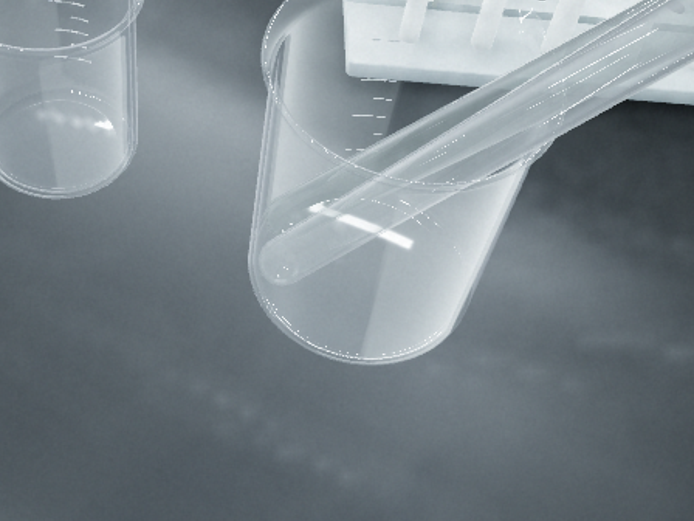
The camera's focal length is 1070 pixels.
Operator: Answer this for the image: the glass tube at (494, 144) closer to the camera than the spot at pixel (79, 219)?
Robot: Yes.
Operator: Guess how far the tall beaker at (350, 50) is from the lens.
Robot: Approximately 30.6 centimeters.
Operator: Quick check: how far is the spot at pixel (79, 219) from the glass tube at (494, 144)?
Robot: Approximately 14.7 centimeters.
